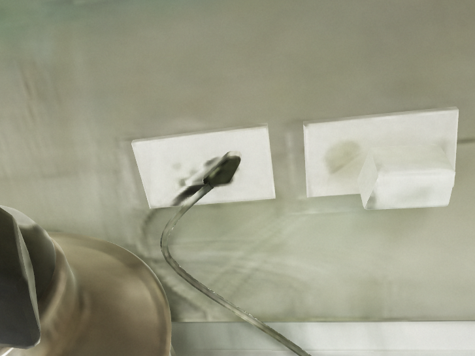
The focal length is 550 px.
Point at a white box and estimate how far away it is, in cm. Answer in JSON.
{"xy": [401, 172], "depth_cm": 41.7}
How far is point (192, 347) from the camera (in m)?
0.583
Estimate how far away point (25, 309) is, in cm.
30.4
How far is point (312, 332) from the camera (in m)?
0.556
